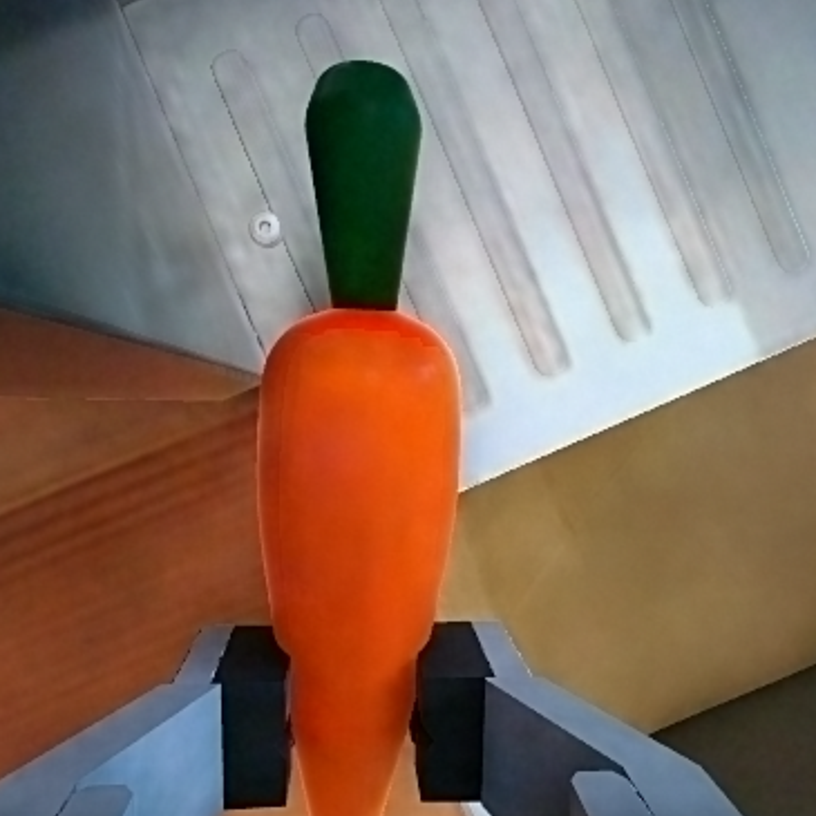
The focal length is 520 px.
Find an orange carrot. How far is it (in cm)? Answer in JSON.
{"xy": [372, 365], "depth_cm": 6.2}
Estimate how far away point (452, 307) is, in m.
0.106
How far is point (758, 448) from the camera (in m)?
0.213
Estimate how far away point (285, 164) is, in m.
0.105
